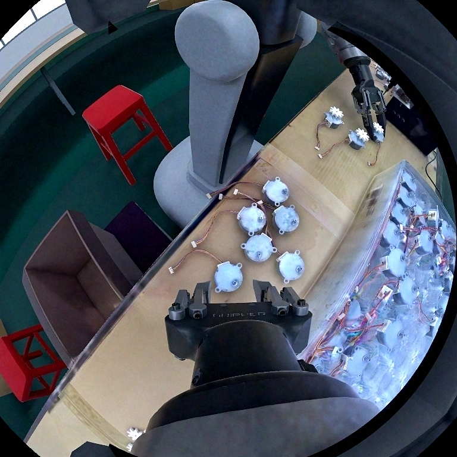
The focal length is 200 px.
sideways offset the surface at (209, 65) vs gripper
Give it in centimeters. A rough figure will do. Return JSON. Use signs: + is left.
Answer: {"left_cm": 3}
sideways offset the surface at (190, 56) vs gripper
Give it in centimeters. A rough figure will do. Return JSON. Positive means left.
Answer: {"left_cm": 6}
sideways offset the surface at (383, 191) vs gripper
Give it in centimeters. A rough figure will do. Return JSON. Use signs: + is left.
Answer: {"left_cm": -25}
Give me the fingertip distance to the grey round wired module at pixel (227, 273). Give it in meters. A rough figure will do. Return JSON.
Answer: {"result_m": 0.03}
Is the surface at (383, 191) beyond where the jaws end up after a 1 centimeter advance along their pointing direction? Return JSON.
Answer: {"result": true}
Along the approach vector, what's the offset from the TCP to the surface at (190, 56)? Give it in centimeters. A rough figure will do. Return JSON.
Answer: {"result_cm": 2}
